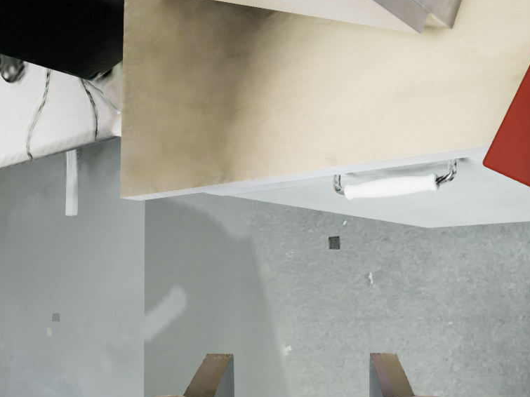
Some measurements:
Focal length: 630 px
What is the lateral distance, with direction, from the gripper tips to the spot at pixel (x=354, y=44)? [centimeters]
4 centimeters right to line up with the spot at pixel (x=354, y=44).
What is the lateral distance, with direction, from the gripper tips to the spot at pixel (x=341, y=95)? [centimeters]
3 centimeters right to line up with the spot at pixel (x=341, y=95).
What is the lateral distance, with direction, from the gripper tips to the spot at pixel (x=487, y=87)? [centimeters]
13 centimeters right to line up with the spot at pixel (x=487, y=87).
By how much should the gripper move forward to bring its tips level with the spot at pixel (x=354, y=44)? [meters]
0.40 meters forward.
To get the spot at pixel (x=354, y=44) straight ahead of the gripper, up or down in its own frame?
In the gripper frame, the vertical direction toward the spot at pixel (x=354, y=44) is up.
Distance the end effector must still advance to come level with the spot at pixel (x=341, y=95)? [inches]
16 inches along the approach axis.
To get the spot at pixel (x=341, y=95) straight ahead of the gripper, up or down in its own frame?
In gripper coordinates, the vertical direction toward the spot at pixel (x=341, y=95) is up.
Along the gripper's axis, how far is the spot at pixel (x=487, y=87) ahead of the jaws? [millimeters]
About 316 millimeters.
